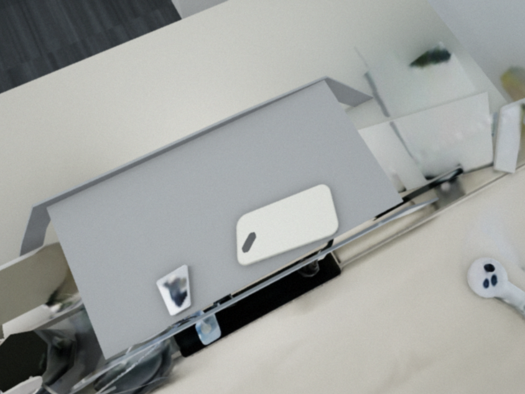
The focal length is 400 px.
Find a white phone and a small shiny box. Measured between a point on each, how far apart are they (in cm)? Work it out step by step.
White phone: pixel (301, 225), depth ≈ 52.7 cm
Small shiny box: pixel (170, 291), depth ≈ 49.4 cm
Offset across the image ≈ 18.3 cm
Depth offset = 52.7 - 49.4 = 3.3 cm
Distance = sqrt(offset across the image^2 + depth offset^2) = sqrt(18.3^2 + 3.3^2) = 18.6 cm
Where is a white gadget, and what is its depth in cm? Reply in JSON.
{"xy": [495, 284], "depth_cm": 64.5}
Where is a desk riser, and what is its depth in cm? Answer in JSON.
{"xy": [244, 170], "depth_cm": 56.0}
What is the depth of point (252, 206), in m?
0.545
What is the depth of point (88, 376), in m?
0.477
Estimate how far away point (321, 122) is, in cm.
58.4
